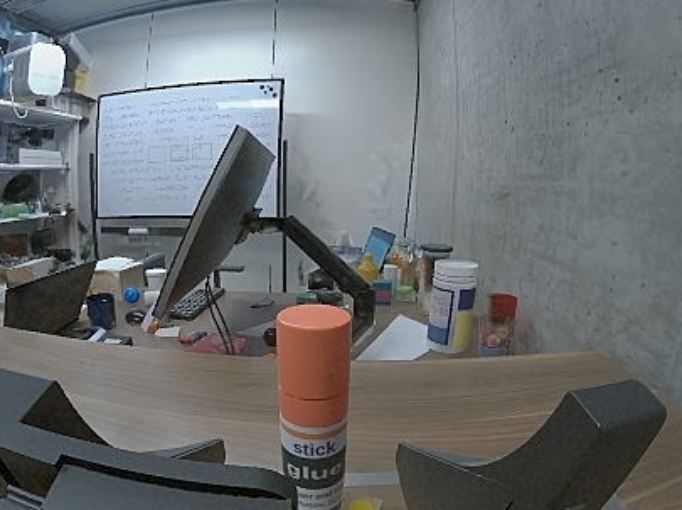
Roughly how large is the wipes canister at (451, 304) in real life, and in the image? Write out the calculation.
True size ≈ 22.1 cm
Opposite edges: (446, 353), (457, 259)
Size in the image = sqrt((457 - 446)^2 + (353 - 259)^2) = 95 px
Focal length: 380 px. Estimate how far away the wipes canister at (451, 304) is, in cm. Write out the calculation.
Depth = focal length * true size / size in the image = 380 * 22.1 / 95 = 88.4 cm
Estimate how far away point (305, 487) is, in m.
0.129
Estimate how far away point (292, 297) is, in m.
1.271
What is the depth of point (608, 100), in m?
0.520
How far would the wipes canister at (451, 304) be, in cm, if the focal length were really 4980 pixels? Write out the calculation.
Depth = focal length * true size / size in the image = 4980 * 22.1 / 95 = 1158.5 cm
